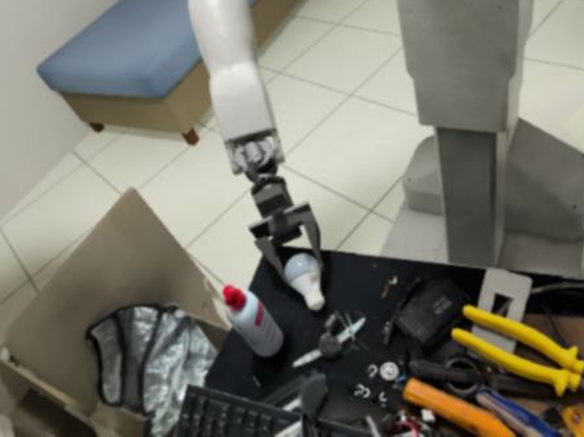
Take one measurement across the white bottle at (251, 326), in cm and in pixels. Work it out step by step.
Physical size ≈ 4.6 cm
Edge pixels: (241, 336), (268, 312)
Size in pixels = √((268 - 241)² + (336 - 312)²) = 36 px
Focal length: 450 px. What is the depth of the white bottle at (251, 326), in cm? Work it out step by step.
Depth = focal length · physical size / size in pixels = 450 · 4.6 / 36 = 57.5 cm
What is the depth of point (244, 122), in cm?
75.2
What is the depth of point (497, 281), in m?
0.618
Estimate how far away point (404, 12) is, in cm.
74.1
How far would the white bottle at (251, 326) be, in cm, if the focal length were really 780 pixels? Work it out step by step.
Depth = focal length · physical size / size in pixels = 780 · 4.6 / 36 = 99.7 cm
